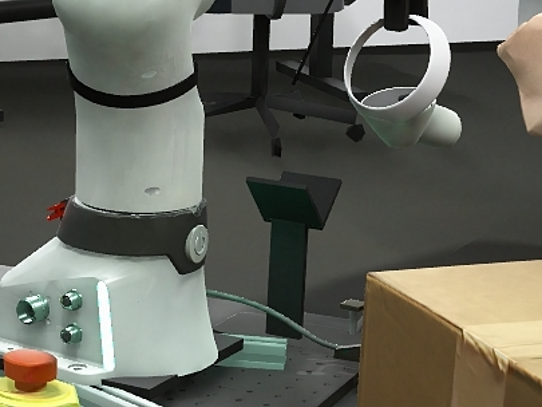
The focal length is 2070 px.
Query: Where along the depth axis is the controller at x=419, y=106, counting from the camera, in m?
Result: About 1.75 metres
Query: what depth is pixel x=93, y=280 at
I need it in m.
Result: About 1.73 metres
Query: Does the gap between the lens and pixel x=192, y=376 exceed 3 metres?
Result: No
